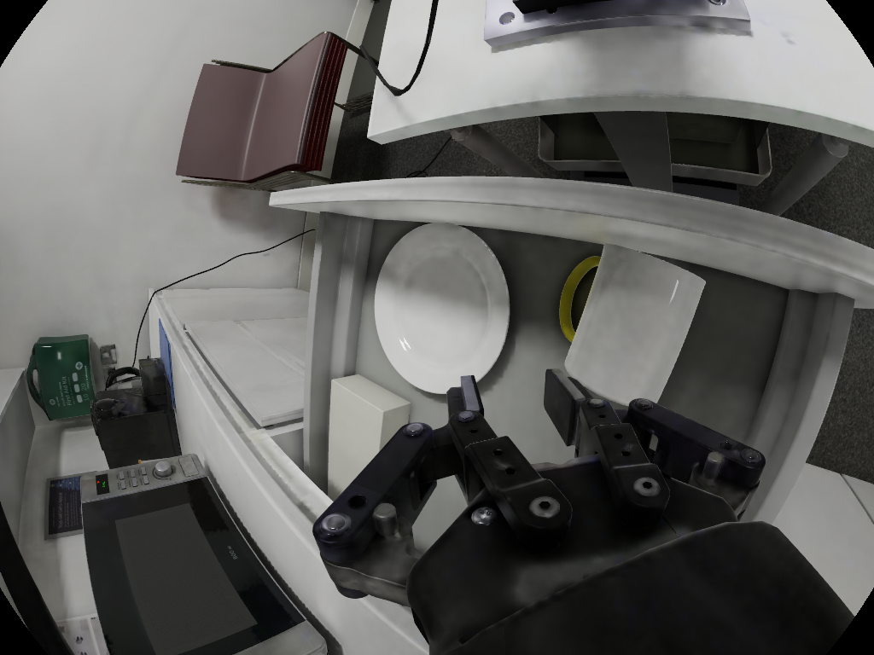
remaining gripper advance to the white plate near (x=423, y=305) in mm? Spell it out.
two hundred forty-seven millimetres
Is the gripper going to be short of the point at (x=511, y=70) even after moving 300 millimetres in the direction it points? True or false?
false
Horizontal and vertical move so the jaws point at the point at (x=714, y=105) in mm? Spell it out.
one hundred seventy-eight millimetres to the right; one hundred ninety-four millimetres up
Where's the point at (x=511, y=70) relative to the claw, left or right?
right
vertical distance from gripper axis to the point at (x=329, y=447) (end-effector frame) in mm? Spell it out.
two hundred twenty-three millimetres down
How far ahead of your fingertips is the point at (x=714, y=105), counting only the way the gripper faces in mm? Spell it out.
fifty-one millimetres
